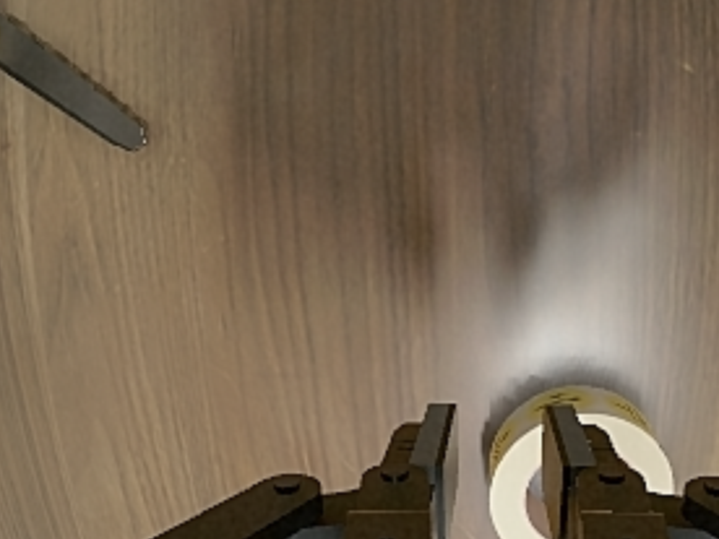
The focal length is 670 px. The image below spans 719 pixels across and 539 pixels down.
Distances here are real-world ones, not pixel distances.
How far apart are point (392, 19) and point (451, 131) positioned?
1.74 inches

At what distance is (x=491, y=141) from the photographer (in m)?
0.217

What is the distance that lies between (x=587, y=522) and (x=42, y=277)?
9.59 inches

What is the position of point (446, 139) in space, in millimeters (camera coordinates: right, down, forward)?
(28, -44, 220)

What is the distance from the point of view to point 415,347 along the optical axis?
9.20 inches

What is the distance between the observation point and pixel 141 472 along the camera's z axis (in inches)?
10.48

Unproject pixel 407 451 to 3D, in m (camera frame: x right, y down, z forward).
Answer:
(0.010, 0.038, 0.136)

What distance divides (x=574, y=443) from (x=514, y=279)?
0.104 metres

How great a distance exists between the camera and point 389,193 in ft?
0.745

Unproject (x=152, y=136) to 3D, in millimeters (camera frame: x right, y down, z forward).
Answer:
(-78, -50, 241)

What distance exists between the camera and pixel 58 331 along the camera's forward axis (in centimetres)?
26.3

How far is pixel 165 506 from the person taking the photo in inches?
10.50

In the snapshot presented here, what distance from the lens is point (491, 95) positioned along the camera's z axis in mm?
215

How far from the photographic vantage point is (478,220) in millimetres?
222

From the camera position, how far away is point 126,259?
0.823ft
